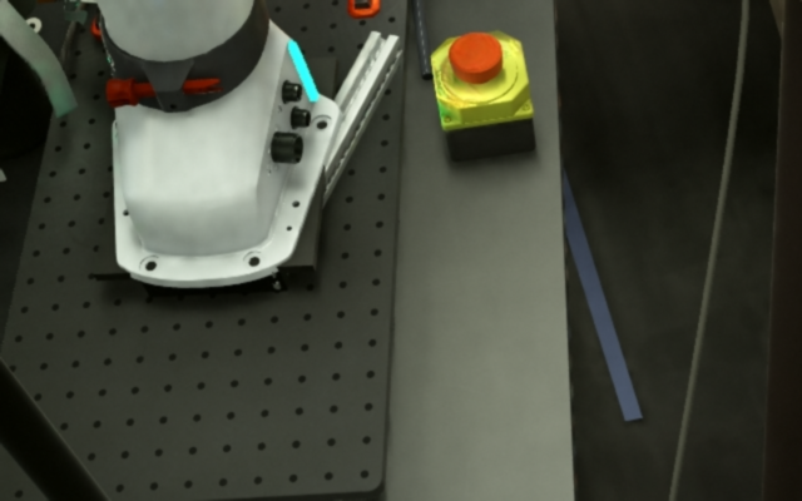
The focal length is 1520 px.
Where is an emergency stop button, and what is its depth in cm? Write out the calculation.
Location: (481, 84)
Opposite edges: (437, 102), (529, 87)
Span in pixels = sqrt((529 - 437)^2 + (102 - 87)^2) = 93 px
Real span: about 7.1 cm
Distance = focal length * real span / span in pixels = 1520 * 7.1 / 93 = 116.0 cm
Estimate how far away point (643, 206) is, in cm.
224.6
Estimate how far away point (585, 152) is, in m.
2.320
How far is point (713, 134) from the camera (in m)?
2.297
